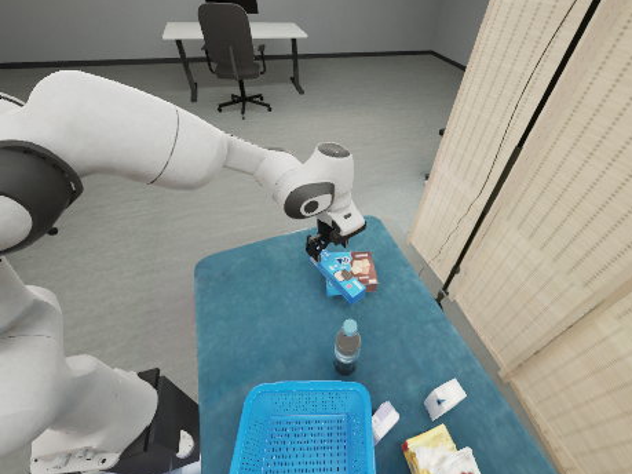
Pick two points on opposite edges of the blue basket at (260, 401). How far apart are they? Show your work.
Real span ≈ 27.1 cm
Opposite edges: (238, 429), (373, 429)
Apparent span = 373 - 238 = 135 px
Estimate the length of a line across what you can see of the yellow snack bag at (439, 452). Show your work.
Real span ≈ 8.8 cm
Opposite edges: (415, 465), (455, 445)
Apparent span = sqrt((455 - 415)^2 + (465 - 445)^2) = 45 px
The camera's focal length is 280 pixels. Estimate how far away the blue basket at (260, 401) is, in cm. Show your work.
Depth = focal length * real span / apparent span = 280 * 27.1 / 135 = 56.2 cm
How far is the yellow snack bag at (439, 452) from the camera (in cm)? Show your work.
Depth = focal length * real span / apparent span = 280 * 8.8 / 45 = 54.8 cm
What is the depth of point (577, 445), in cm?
106.5
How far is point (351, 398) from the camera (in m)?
0.65
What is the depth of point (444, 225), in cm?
163.6
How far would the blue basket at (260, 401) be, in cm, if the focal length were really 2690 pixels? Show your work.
Depth = focal length * real span / apparent span = 2690 * 27.1 / 135 = 540.0 cm
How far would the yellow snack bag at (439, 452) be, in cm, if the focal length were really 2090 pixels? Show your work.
Depth = focal length * real span / apparent span = 2090 * 8.8 / 45 = 408.7 cm
